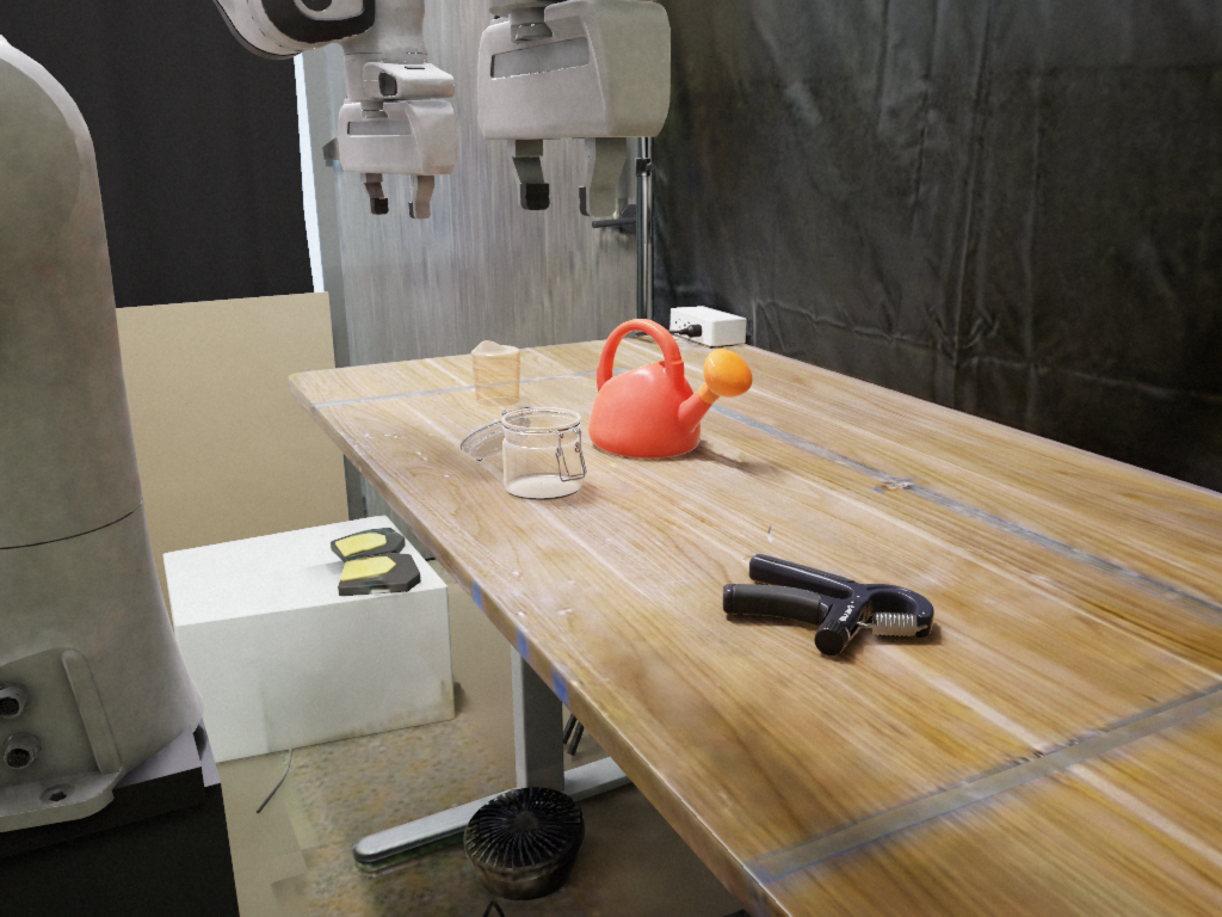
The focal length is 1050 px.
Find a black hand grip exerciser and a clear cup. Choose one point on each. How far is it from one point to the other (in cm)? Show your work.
Black hand grip exerciser: pixel (809, 595), depth ~ 78.8 cm
Clear cup: pixel (494, 357), depth ~ 137.4 cm
Gap in the image plane ~ 38.0 cm
Depth gap = 137.4 - 78.8 = 58.6 cm
Straight-line distance = sqrt(gap in the image plane**2 + depth gap**2) = sqrt(38.0**2 + 58.6**2) = 69.8 cm
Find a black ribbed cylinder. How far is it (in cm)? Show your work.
Position in the image: (504, 843)
Opposite edges: (464, 843), (582, 843)
Apparent size = 582 - 464 = 118 px
Physical size ~ 20.1 cm
Distance from the camera = focal length * physical size / apparent size = 1050 * 20.1 / 118 = 178.9 cm
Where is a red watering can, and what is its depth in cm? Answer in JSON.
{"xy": [653, 399], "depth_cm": 116.7}
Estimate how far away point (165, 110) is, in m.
2.451
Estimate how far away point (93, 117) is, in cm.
237.2
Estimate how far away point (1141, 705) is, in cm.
67.9
